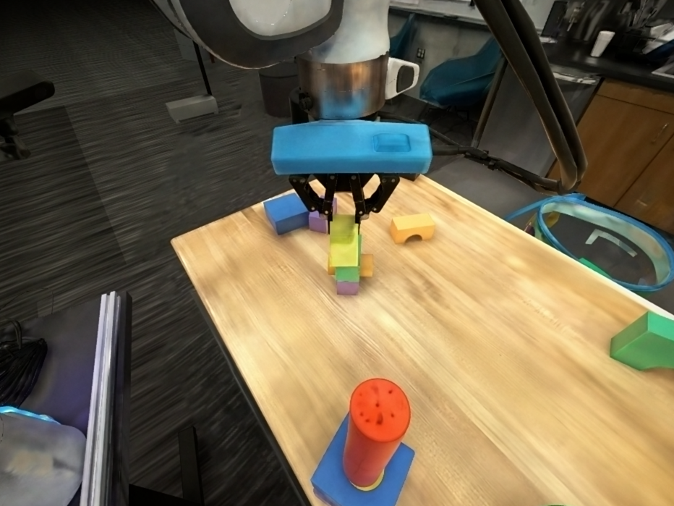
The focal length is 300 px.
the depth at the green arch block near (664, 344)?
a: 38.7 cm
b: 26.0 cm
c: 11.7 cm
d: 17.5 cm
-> a: 38.7 cm
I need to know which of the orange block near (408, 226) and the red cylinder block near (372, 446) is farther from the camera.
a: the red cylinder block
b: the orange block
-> b: the orange block
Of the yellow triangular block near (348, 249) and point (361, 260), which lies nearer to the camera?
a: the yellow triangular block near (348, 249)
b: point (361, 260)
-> a: the yellow triangular block near (348, 249)
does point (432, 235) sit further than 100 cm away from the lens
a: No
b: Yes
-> a: No
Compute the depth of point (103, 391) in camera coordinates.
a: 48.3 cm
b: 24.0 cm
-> a: 48.3 cm
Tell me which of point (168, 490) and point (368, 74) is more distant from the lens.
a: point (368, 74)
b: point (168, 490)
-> b: point (168, 490)
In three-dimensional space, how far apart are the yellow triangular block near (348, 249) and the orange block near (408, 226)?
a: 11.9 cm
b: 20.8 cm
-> b: 20.8 cm
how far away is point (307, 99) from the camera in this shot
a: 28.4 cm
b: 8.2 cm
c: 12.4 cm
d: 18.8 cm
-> a: 28.4 cm
